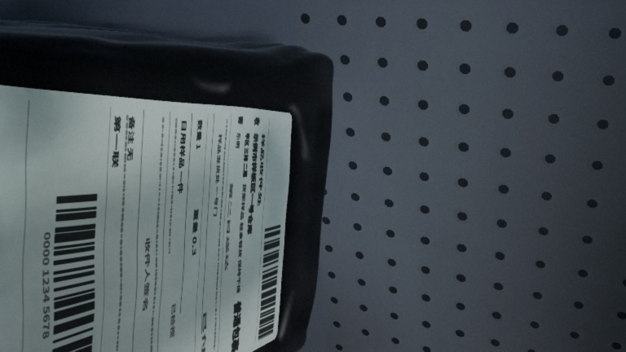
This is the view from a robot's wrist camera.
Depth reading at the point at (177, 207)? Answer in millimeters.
208 mm.

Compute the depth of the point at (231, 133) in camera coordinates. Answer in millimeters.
231 mm.

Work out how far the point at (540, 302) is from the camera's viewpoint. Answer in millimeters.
418 mm.

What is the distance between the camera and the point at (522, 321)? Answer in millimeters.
432 mm.

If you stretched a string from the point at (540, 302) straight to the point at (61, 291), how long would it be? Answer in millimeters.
332 mm.

